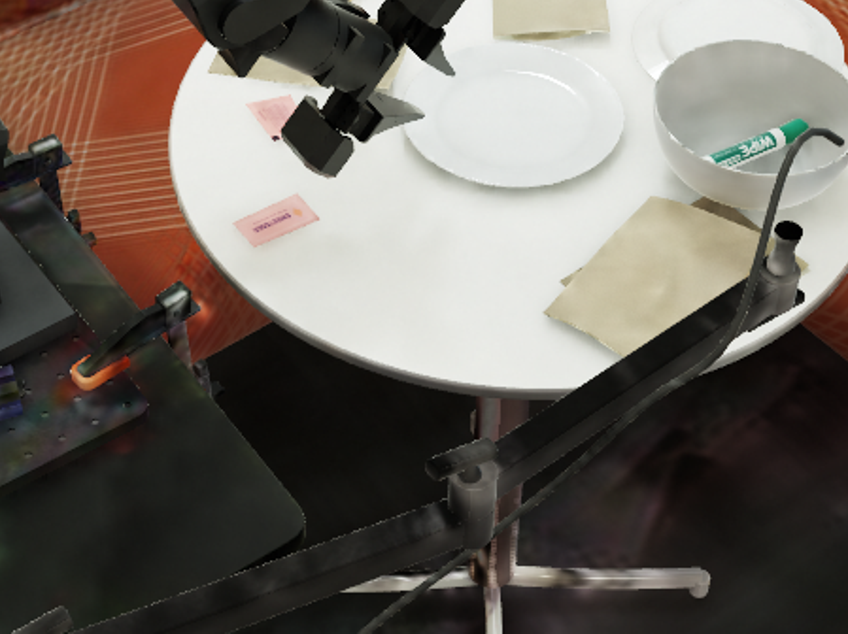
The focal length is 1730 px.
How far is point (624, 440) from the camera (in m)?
2.135
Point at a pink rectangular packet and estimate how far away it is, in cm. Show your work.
Pixel: (252, 225)
Edges: (243, 236), (309, 205)
Size in the image = √((309 − 243)² + (236 − 205)²) = 73 px
Physical size ≈ 6.2 cm
Depth = focal length × physical size / size in the image = 1730 × 6.2 / 73 = 146.9 cm
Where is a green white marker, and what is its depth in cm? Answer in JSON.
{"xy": [777, 136], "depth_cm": 143.5}
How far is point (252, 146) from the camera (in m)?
1.473
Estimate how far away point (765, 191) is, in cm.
135.3
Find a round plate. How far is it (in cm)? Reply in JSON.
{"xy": [503, 112], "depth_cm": 149.7}
